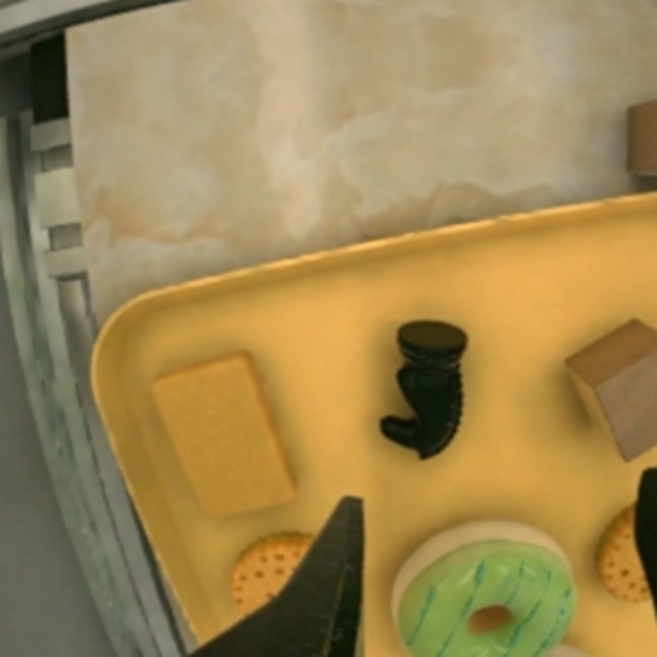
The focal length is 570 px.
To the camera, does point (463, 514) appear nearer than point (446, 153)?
No

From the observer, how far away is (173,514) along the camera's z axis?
0.199 m

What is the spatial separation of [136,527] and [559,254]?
203 millimetres

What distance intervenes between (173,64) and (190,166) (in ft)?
0.114

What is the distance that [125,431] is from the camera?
0.185 m

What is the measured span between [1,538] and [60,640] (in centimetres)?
7.1

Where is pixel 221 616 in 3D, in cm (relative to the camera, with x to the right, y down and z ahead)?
(-4.5, 11.8, 21.2)

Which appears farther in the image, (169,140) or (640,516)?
(169,140)

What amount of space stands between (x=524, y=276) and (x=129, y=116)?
138 millimetres

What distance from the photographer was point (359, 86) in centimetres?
16.5

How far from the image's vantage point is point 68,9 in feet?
0.531

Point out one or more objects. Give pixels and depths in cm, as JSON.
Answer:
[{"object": "small brown wooden block", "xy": [642, 400], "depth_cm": 14.9}, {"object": "rectangular biscuit", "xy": [247, 450], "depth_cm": 18.0}, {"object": "green donut", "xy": [452, 607], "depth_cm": 17.1}]

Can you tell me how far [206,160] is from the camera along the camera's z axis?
0.568 feet

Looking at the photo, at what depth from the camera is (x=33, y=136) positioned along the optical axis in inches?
7.50

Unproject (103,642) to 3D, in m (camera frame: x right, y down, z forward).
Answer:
(-0.135, 0.182, 0.283)

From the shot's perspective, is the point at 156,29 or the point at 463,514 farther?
the point at 463,514

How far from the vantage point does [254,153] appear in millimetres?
172

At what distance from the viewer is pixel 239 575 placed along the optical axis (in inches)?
7.59
